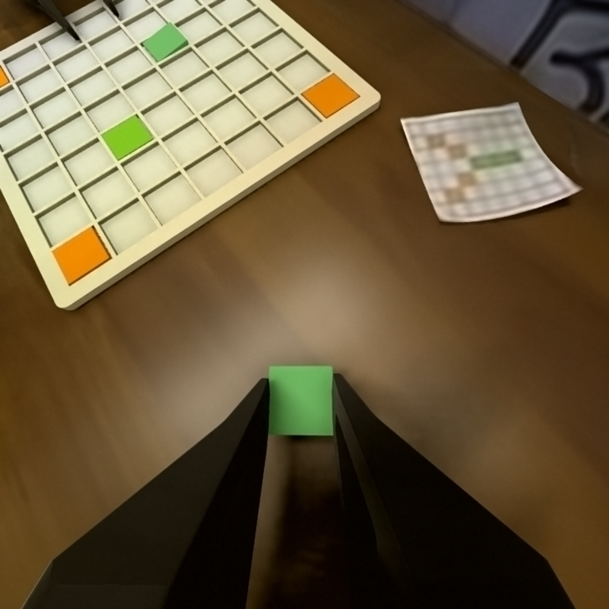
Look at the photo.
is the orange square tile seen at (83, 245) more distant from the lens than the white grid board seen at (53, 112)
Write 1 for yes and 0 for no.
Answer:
0
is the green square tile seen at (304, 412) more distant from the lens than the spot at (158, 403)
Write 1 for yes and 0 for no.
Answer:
0
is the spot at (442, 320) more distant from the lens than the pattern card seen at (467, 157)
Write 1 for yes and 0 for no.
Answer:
0
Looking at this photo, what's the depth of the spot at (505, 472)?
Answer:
It's roughly 12.4 cm from the lens.
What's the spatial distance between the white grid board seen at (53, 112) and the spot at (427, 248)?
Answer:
They're about 26.8 cm apart.
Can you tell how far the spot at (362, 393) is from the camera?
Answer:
13.7 cm from the camera.
